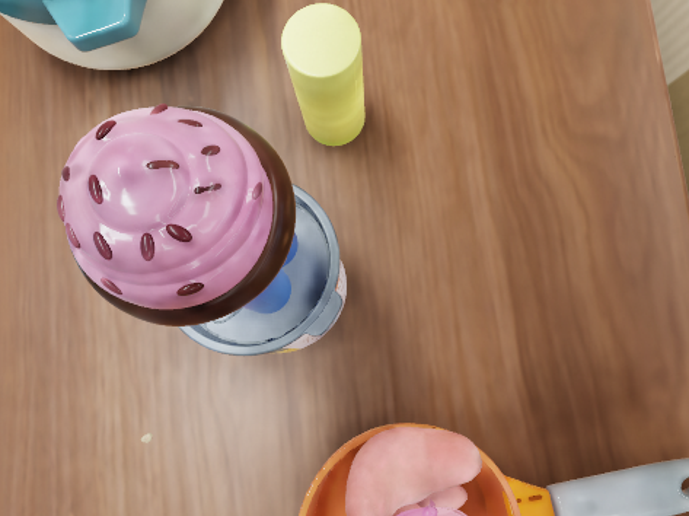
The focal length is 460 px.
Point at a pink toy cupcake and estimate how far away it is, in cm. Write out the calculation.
Location: (217, 185)
Edge pixels: (71, 251), (288, 173)
Span in pixels = sqrt((288 - 71)^2 + (251 - 173)^2) = 231 px
Physical span ≈ 4.6 cm
Depth = focal length * physical span / span in pixels = 460 * 4.6 / 231 = 9.2 cm
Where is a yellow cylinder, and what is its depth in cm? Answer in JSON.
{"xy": [324, 86], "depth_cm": 17.7}
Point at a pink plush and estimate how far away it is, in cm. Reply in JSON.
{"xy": [410, 465], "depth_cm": 16.6}
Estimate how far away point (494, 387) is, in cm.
21.4
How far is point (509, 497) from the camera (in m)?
0.18
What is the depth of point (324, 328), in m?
0.16
